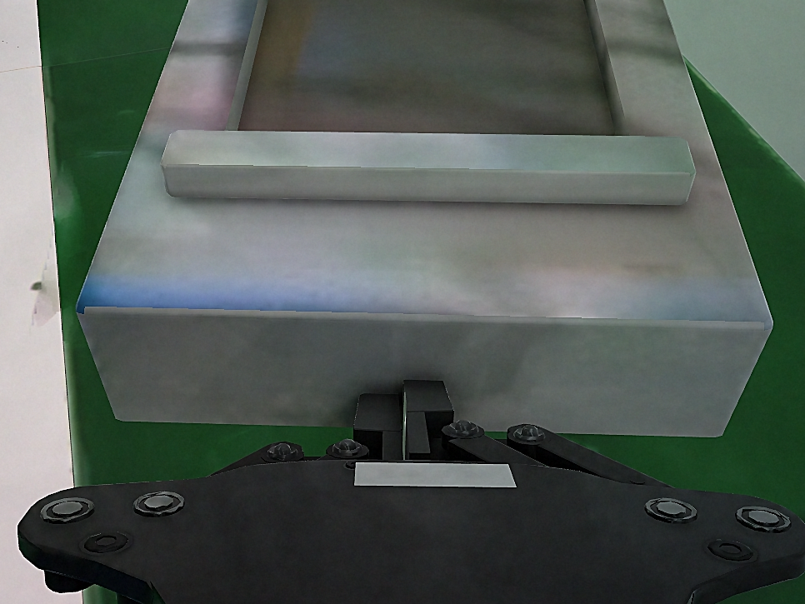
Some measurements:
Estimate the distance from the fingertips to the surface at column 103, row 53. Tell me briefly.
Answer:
33.7 centimeters, roughly.
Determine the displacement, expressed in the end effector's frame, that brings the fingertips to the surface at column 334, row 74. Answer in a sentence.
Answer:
Move 1.5 centimeters to the left, 6.5 centimeters up and 5.7 centimeters forward.
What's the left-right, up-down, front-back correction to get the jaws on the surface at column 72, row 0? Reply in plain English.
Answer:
Should be 16.6 centimeters to the left, 10.9 centimeters up and 34.0 centimeters forward.
